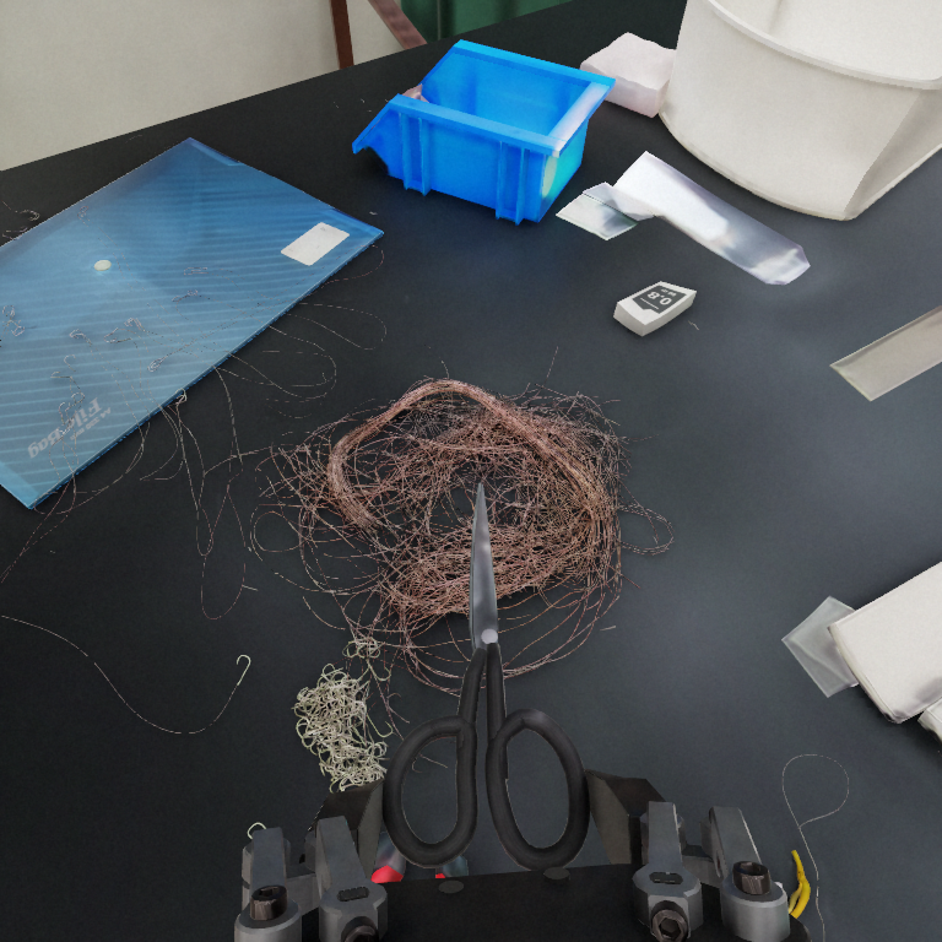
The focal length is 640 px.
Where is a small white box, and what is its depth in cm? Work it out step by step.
Pixel: (649, 315)
Edges: (621, 323), (689, 289)
Size in the image = sqrt((689 - 621)^2 + (323 - 289)^2) = 76 px
Physical size: about 6.0 cm
Distance = focal length * physical size / size in the image = 640 * 6.0 / 76 = 50.5 cm
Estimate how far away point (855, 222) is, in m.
0.56
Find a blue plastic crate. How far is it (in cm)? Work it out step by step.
Pixel: (508, 156)
Edges: (393, 96), (582, 157)
Size in the image = sqrt((582 - 393)^2 + (157 - 96)^2) = 199 px
Physical size: about 17.5 cm
Distance = focal length * physical size / size in the image = 640 * 17.5 / 199 = 56.3 cm
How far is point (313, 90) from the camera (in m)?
0.67
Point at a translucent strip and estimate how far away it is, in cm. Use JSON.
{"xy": [903, 364], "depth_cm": 46.6}
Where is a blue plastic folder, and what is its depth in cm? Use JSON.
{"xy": [153, 201], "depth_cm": 55.3}
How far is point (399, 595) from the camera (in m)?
0.36
